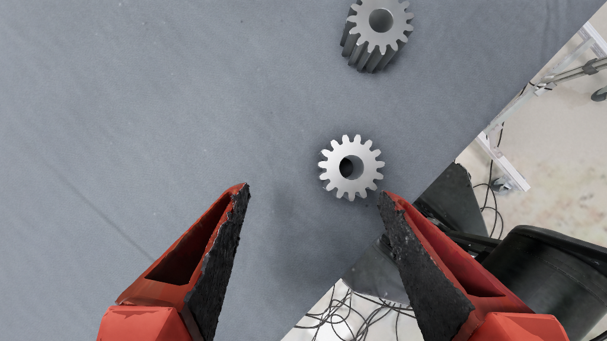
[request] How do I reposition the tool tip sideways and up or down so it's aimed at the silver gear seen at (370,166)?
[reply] It needs 1.4 in to the right and 0.3 in up.
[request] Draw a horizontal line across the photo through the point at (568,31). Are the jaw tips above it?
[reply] No.
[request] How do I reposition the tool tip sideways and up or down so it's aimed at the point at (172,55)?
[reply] It needs 4.2 in to the left and 2.7 in up.
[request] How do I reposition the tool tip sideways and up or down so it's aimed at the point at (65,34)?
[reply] It needs 7.3 in to the left and 3.2 in up.
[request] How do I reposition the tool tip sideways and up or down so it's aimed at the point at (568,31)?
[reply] It needs 7.6 in to the right and 3.3 in up.
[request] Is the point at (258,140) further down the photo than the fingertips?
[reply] No.
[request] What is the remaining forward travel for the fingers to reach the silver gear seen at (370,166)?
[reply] That'd be 1.0 in.
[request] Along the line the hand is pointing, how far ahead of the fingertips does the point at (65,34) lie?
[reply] That'd be 3.5 in.
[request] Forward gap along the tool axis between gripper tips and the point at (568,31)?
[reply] Around 3.9 in to go.
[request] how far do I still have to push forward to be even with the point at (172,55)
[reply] It's 3.3 in.
